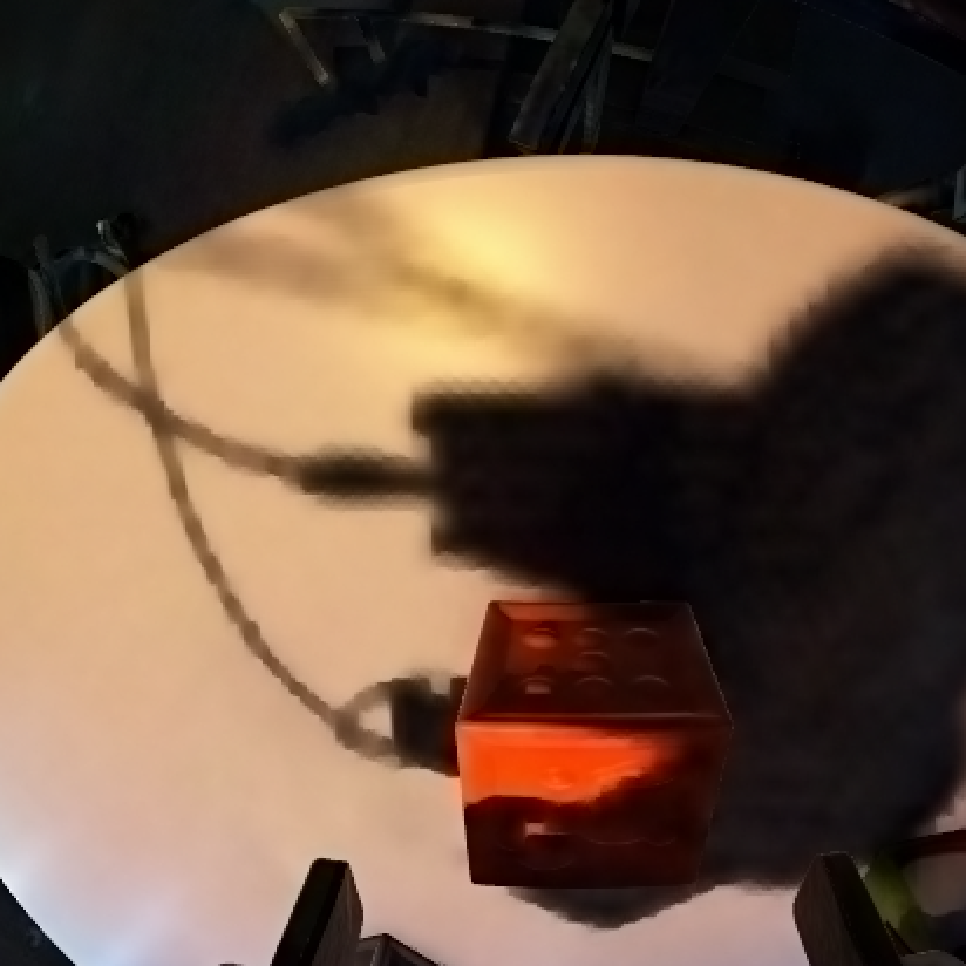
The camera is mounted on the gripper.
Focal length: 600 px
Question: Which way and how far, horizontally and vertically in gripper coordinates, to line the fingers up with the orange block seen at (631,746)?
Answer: Right 0.4 in and up 0.8 in

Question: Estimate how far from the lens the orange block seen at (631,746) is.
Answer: 4.1 in

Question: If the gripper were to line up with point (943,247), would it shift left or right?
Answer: Right

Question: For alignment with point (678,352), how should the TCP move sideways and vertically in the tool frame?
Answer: Right 1.0 in and up 3.6 in

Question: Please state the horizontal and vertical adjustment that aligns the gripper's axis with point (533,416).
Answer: Left 0.4 in and up 3.0 in

